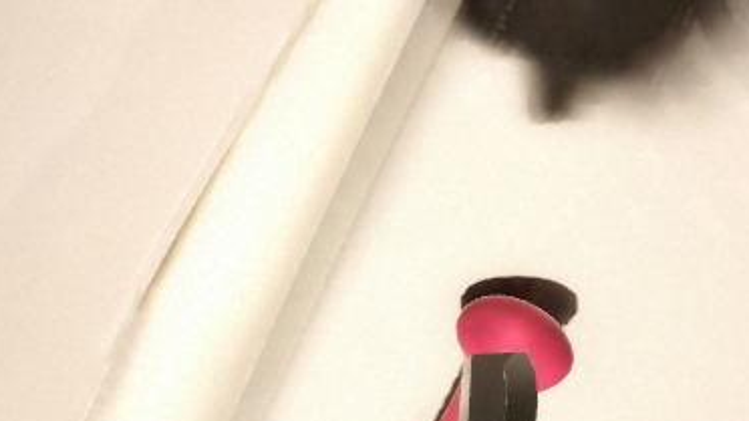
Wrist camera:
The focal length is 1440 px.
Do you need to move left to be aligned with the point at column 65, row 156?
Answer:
Yes
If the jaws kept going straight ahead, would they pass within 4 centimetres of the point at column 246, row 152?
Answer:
No
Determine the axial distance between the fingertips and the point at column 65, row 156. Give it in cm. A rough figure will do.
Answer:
About 9 centimetres
